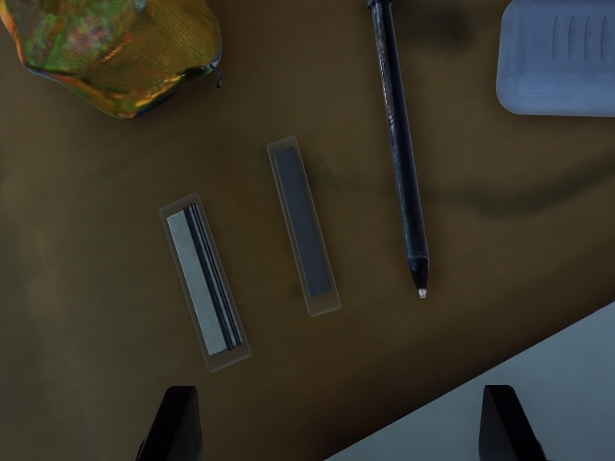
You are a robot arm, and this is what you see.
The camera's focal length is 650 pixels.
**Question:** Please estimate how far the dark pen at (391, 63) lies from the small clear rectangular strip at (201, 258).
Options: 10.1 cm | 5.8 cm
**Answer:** 10.1 cm

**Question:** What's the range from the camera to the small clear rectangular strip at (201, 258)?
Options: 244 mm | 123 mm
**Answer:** 244 mm

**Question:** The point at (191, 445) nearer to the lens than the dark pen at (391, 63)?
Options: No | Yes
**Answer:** Yes

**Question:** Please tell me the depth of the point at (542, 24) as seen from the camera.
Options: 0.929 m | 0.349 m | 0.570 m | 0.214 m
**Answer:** 0.214 m

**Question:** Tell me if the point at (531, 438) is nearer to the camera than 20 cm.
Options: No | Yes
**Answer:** Yes

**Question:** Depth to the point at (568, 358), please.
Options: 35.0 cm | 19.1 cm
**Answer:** 19.1 cm

